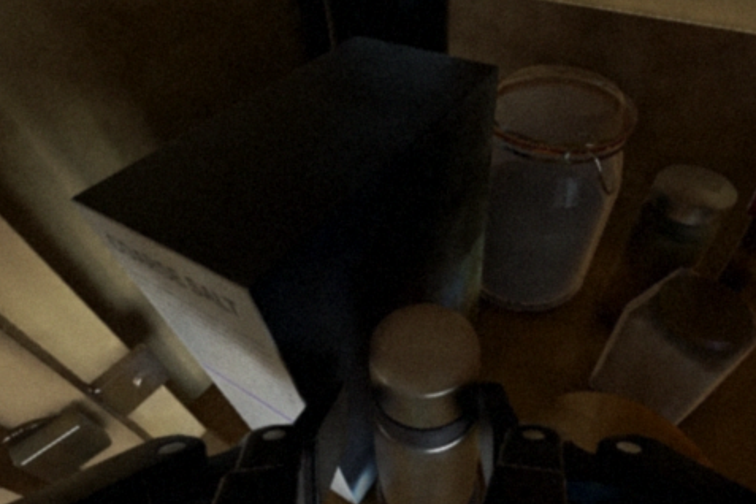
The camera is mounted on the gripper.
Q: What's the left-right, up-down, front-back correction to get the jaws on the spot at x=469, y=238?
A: Right by 2.5 centimeters / up by 5.7 centimeters / forward by 8.4 centimeters.
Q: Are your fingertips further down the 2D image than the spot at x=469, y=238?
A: Yes.
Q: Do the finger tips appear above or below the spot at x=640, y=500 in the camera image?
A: Above.
